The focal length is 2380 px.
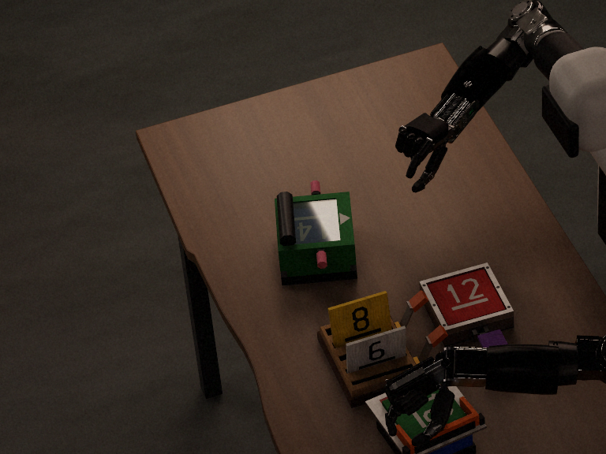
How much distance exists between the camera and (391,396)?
3996 mm

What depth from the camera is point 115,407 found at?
209.95 inches

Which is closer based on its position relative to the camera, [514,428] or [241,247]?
[514,428]

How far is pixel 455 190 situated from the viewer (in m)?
4.67

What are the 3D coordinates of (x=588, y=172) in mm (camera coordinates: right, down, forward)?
(693, -133, 5773)

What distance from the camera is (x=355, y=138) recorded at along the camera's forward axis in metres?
4.80

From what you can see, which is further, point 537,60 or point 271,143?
point 271,143

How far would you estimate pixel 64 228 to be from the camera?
576.4 centimetres

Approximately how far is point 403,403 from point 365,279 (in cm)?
56.5

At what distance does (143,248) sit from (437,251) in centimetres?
130.7

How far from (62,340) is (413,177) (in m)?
1.16

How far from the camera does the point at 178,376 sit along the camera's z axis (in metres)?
5.39

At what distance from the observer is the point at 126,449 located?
5.24m

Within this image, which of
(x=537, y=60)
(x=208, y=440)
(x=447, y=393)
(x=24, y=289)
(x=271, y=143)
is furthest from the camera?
(x=24, y=289)

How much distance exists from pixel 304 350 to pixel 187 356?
1072 mm

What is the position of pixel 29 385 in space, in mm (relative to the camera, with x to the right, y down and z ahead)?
(-620, 359, 5400)

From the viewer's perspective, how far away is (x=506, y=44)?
4.53m
